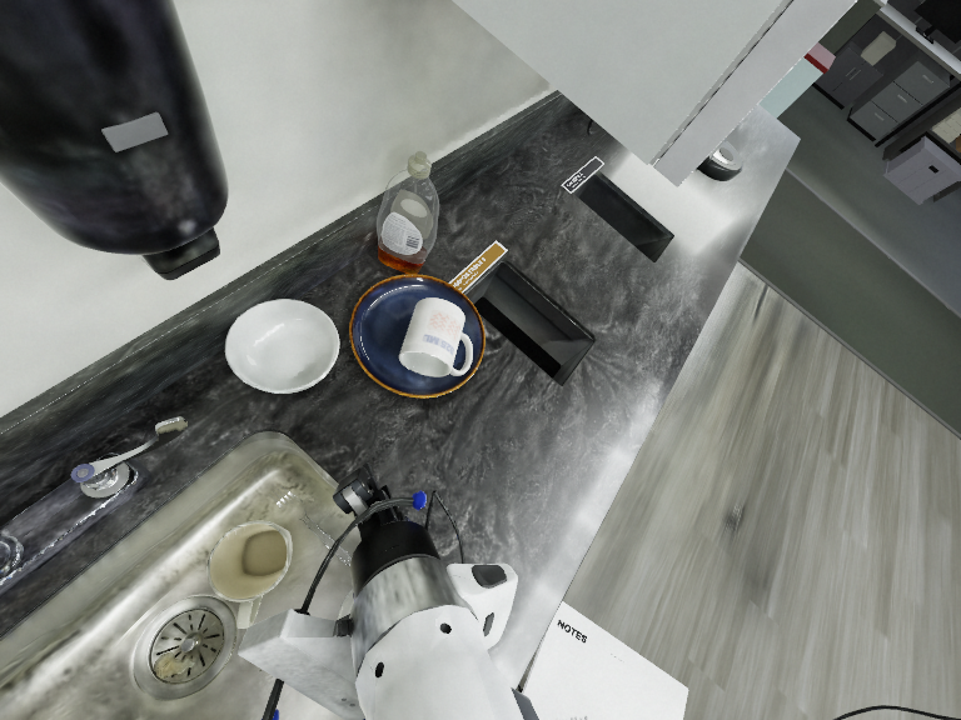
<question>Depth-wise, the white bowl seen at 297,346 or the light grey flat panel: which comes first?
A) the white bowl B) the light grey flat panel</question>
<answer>B) the light grey flat panel</answer>
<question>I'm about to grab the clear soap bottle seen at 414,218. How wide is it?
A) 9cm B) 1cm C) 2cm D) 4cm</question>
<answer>A) 9cm</answer>
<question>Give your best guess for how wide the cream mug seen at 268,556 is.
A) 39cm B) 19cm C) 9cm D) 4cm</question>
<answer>C) 9cm</answer>
